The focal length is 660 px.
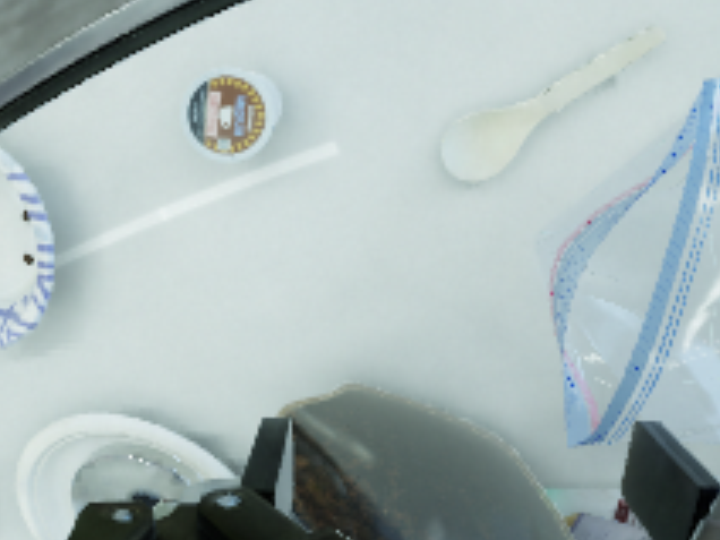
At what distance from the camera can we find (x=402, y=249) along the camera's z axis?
0.39 meters

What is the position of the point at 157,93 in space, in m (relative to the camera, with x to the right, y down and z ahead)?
(-0.117, -0.107, 0.370)

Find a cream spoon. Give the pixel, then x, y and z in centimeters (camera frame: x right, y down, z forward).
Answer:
[473, 144], at (6.3, -7.1, 36.1)

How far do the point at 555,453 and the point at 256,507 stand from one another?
0.37 metres

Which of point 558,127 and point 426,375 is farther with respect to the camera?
point 426,375

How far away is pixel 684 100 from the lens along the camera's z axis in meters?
0.34

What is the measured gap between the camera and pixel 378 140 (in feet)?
1.21

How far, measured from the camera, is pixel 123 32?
0.41 m

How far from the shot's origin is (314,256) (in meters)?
0.40

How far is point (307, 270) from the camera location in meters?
0.40

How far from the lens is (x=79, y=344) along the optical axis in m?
0.44

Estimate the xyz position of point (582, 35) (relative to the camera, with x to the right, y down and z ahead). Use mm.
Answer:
(121, -131, 335)

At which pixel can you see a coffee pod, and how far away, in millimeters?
(232, 106), 324 millimeters

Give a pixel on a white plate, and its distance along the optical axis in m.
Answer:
(52,480), 0.483 m

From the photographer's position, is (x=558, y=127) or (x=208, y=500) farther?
(x=558, y=127)

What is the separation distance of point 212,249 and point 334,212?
81 millimetres

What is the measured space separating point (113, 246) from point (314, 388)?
163mm

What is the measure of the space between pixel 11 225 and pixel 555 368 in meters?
0.37

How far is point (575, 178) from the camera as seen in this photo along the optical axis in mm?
363
